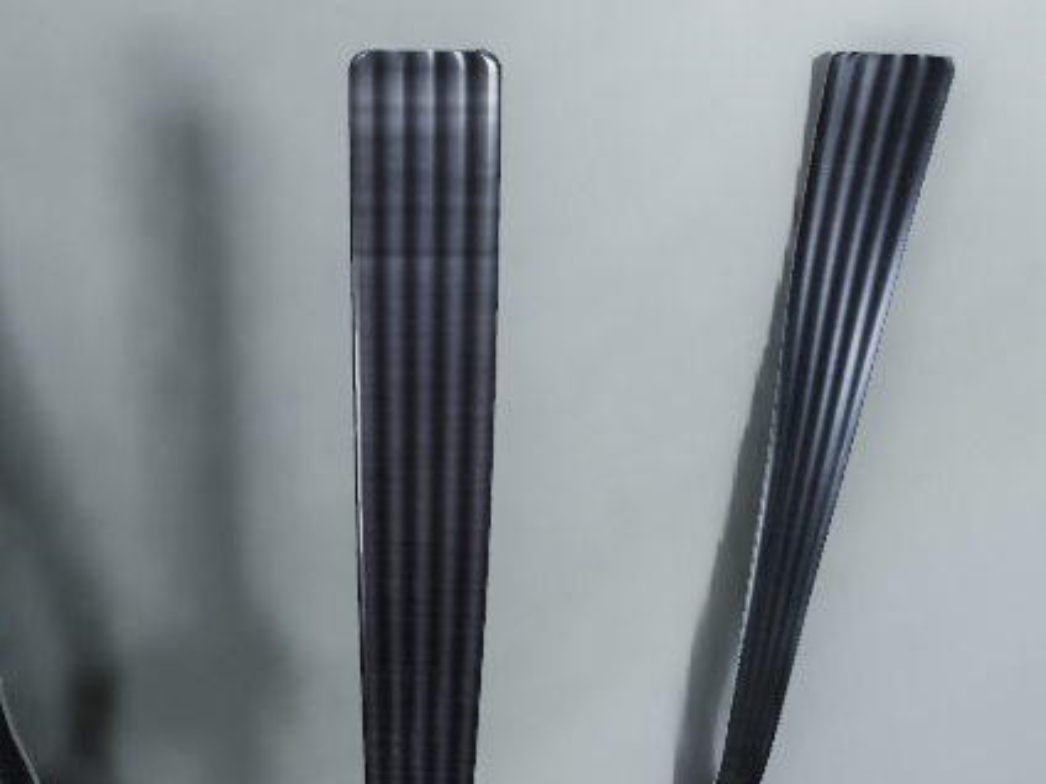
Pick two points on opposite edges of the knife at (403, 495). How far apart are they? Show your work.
Physical size ≈ 1.3 cm
Opposite edges: (355, 495), (490, 495)
Size in pixels = 490 - 355 = 135 px
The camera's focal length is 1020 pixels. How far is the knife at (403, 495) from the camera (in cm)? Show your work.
Depth = focal length × physical size / size in pixels = 1020 × 1.3 / 135 = 9.8 cm
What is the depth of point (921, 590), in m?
0.171
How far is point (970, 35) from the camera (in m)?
0.131
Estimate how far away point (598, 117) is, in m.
0.135
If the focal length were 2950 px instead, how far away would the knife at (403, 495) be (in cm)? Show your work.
Depth = focal length × physical size / size in pixels = 2950 × 1.3 / 135 = 28.4 cm
